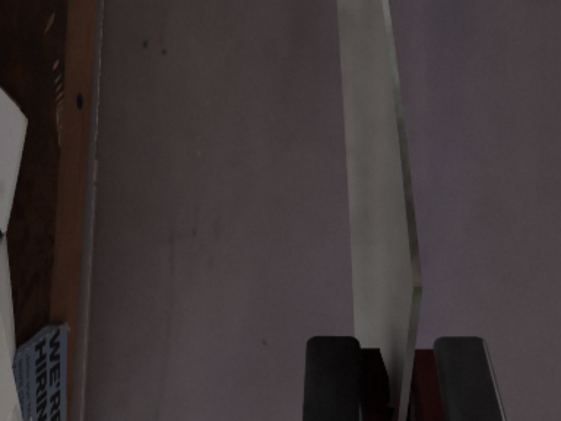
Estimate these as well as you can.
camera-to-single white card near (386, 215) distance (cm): 9.8
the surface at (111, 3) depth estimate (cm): 49.2
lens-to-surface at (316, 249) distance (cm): 47.5
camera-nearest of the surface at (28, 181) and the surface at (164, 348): surface at (28, 181)
